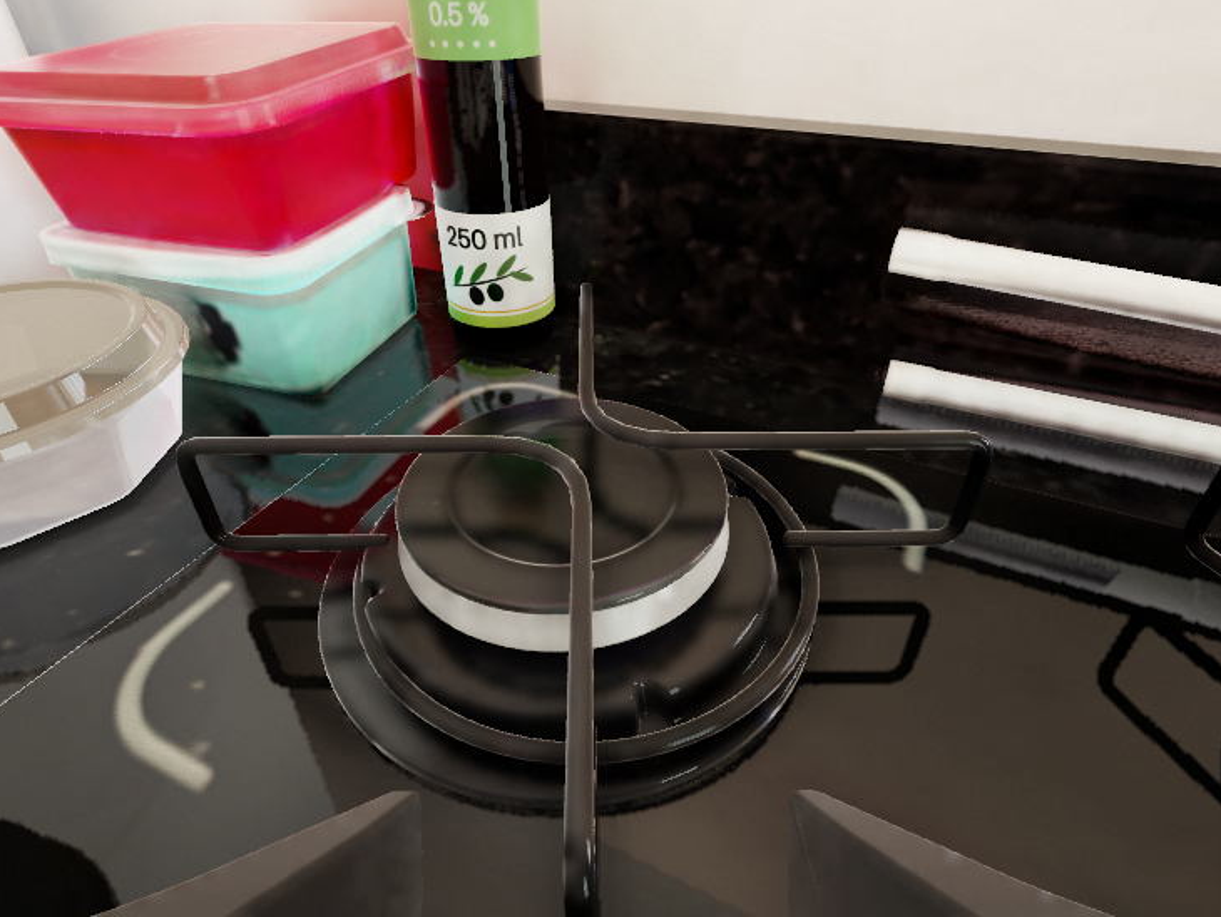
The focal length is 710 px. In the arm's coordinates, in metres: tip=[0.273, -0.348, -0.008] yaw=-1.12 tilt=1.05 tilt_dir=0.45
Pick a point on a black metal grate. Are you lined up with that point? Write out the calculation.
Black metal grate: pixel (576, 850)
Where the gripper would land, going straight down: below the picture
Offset right in the picture ≈ -0.004 m
Offset up in the picture ≈ 0.012 m
Picture right, in the arm's axes = (cos(yaw), sin(yaw)) = (cos(-1.12), sin(-1.12)) = (0.436, -0.900)
Picture up, in the arm's axes = (-sin(yaw), cos(yaw)) = (0.900, 0.436)
Move = offset right × picture right + offset up × picture up = -0.004 × (0.436, -0.900) + 0.012 × (0.900, 0.436) = (0.009, 0.009) m
Target = tip + move = (0.273, -0.348) + (0.009, 0.009) = (0.282, -0.339) m
Distance to move = √(0.009² + 0.009²) = 0.013 m
Lined up (within 0.02 m)? 0.013 < 0.02, so yes
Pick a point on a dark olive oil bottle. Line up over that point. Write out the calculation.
Dark olive oil bottle: pixel (494, 104)
Where the gripper would land, going straight down: below the picture
Offset right in the picture ≈ -0.045 m
Offset up in the picture ≈ 0.266 m
Picture right, in the arm's axes = (cos(yaw), sin(yaw)) = (cos(-1.12), sin(-1.12)) = (0.436, -0.900)
Picture up, in the arm's axes = (-sin(yaw), cos(yaw)) = (0.900, 0.436)
Move = offset right × picture right + offset up × picture up = -0.045 × (0.436, -0.900) + 0.266 × (0.900, 0.436) = (0.220, 0.156) m
Target = tip + move = (0.273, -0.348) + (0.220, 0.156) = (0.493, -0.192) m
Distance to move = √(0.220² + 0.156²) = 0.270 m
Lined up before the move (within 0.02 m)? 0.270 ≥ 0.02, so no
